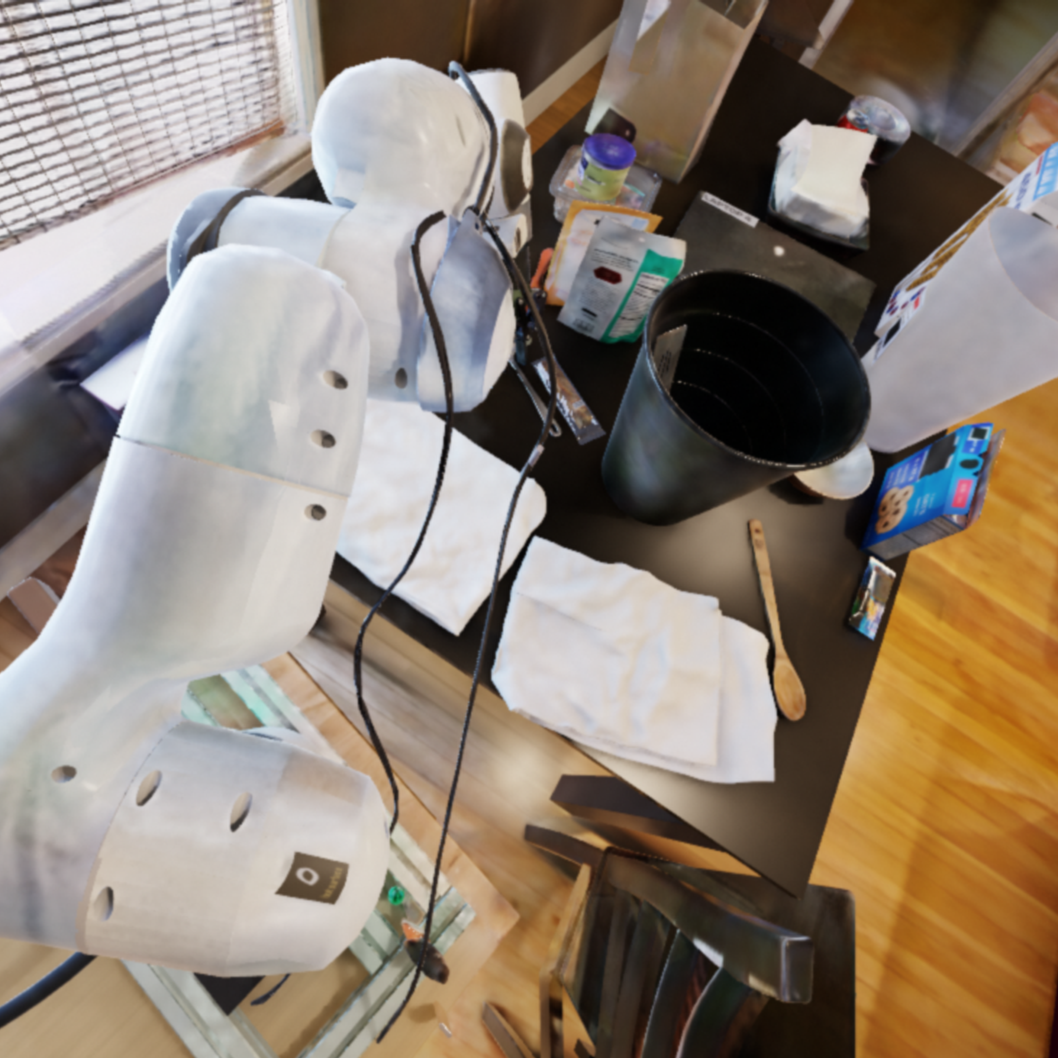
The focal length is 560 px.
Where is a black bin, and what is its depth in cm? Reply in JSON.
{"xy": [747, 405], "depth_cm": 78.6}
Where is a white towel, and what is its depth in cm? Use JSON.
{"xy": [616, 665], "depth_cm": 73.4}
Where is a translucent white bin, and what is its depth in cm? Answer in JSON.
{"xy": [955, 336], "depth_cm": 76.6}
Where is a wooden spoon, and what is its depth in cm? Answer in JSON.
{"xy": [787, 694], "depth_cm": 78.1}
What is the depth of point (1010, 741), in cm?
170.0
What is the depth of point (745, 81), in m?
1.329
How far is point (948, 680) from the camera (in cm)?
173.5
